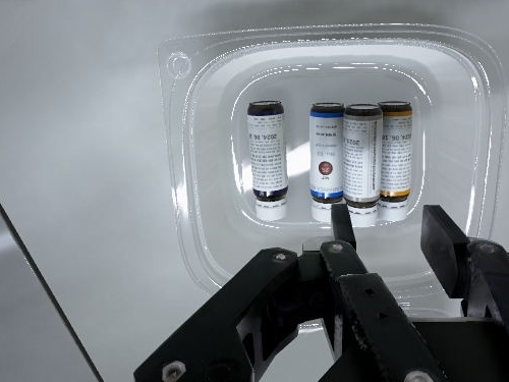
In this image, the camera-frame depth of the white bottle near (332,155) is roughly 9 in.
